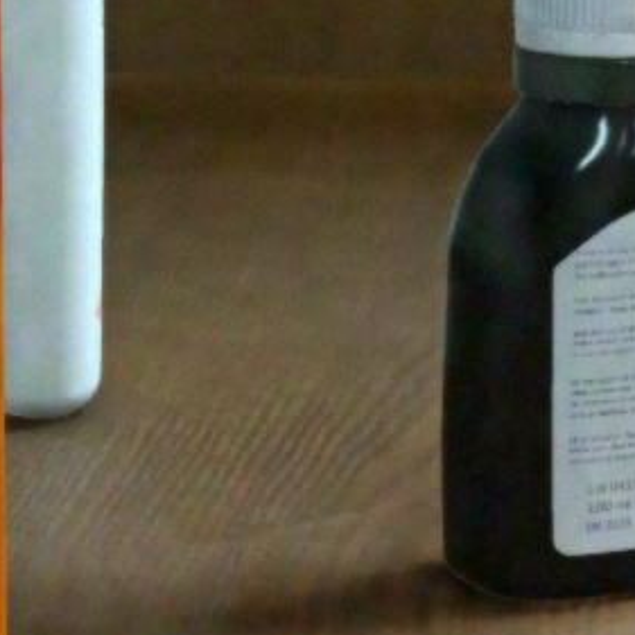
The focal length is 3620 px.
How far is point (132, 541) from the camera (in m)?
0.644
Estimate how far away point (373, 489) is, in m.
0.676
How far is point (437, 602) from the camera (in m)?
0.611
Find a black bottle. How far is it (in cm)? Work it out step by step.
Position in the image: (593, 387)
Edge pixels: (586, 598), (602, 34)
Apparent size = sqrt((602 - 586)^2 + (598 - 34)^2) = 564 px
Real size ≈ 9.5 cm
Depth = focal length * real size / apparent size = 3620 * 9.5 / 564 = 61.0 cm
